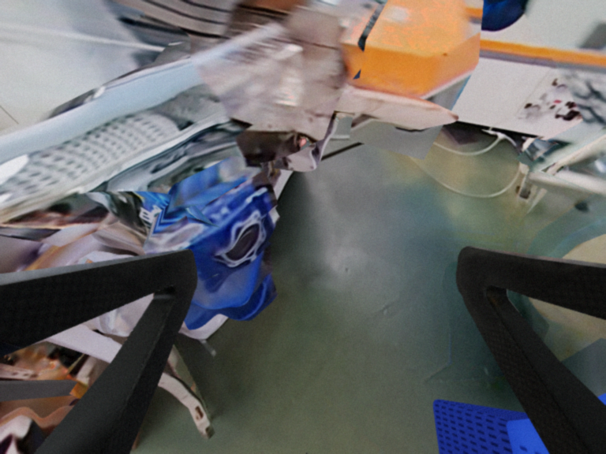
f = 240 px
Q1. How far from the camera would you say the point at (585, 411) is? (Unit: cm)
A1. 5.3 centimetres from the camera.

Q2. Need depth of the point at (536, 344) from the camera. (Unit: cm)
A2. Maybe 6.3 centimetres.

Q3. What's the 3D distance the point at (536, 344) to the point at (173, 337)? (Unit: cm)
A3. Around 10.0 centimetres, point to point.

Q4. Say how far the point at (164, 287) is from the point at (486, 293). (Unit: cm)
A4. My estimate is 9.4 centimetres.

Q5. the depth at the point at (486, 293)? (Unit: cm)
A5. The depth is 7.3 centimetres.

